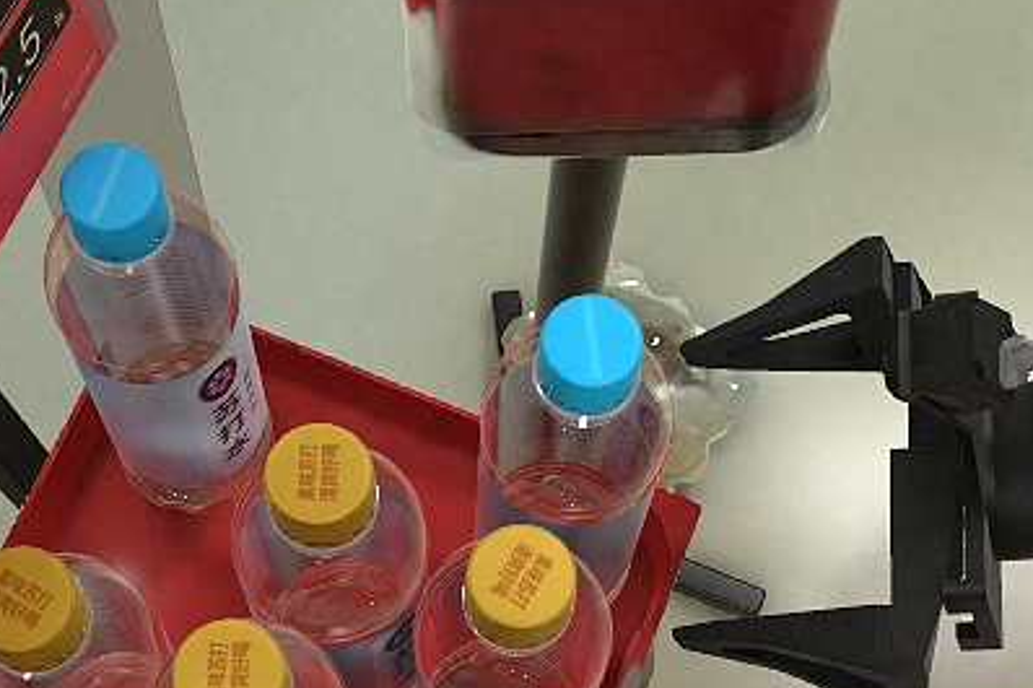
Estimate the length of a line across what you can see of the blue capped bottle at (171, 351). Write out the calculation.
True size ~ 5.6 cm
Edges: (83, 377), (248, 330)
Size in the image = sqrt((248 - 83)**2 + (377 - 330)**2) = 172 px
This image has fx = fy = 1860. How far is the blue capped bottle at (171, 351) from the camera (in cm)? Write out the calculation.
Distance = focal length * true size / size in the image = 1860 * 5.6 / 172 = 60.6 cm
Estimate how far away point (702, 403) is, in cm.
143.7
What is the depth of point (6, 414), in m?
0.768
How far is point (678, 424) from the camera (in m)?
1.429
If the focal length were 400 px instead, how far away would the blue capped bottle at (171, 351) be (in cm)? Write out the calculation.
Distance = focal length * true size / size in the image = 400 * 5.6 / 172 = 13.0 cm
